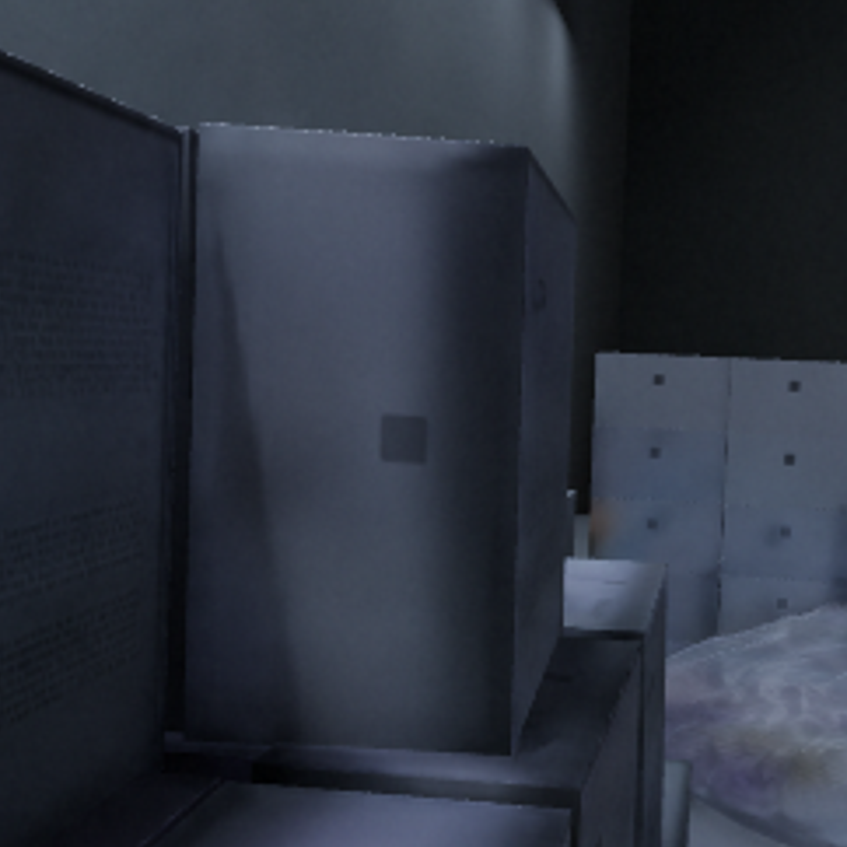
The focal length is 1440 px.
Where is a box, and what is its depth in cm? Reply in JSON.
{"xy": [698, 453], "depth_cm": 86.9}
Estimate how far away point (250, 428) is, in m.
0.19
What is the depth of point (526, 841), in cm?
16.6
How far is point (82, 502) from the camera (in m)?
0.16
